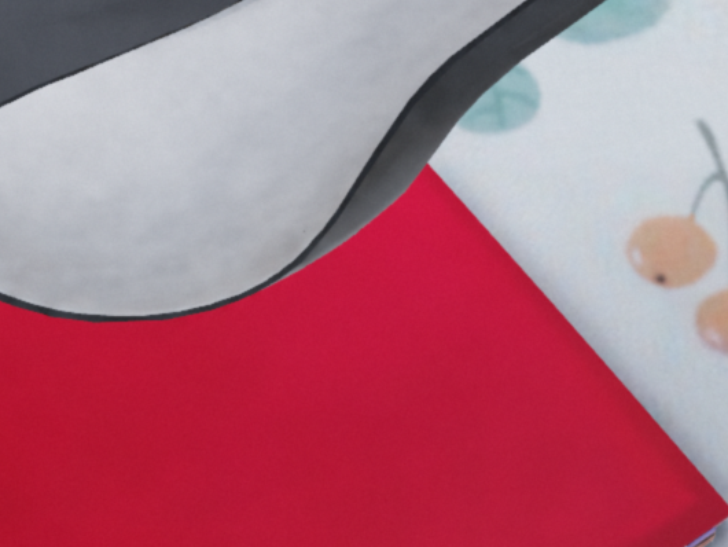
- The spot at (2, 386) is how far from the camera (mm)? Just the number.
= 1170
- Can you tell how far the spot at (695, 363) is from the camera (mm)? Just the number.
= 1189
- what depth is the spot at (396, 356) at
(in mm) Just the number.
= 1177
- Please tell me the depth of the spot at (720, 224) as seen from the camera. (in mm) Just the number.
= 1207
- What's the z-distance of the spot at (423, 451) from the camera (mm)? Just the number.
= 1166
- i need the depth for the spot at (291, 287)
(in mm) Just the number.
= 1184
